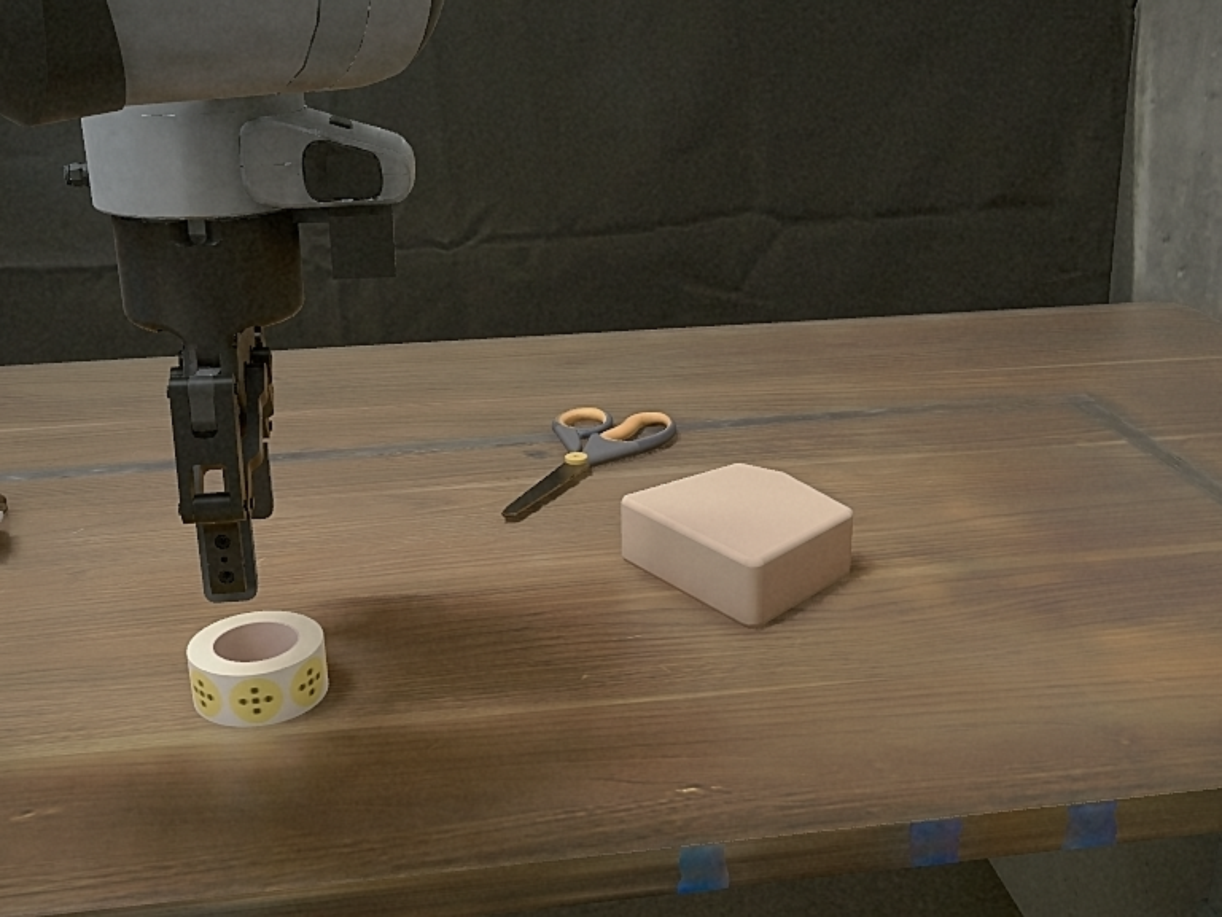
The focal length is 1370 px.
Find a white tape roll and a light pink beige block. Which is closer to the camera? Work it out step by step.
White tape roll: at (271, 690), depth ~ 62.6 cm
Light pink beige block: at (745, 522), depth ~ 74.1 cm
Depths: 62.6 < 74.1
Closer: white tape roll
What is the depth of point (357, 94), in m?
1.246
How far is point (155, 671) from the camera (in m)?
0.680
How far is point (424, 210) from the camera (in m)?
1.282
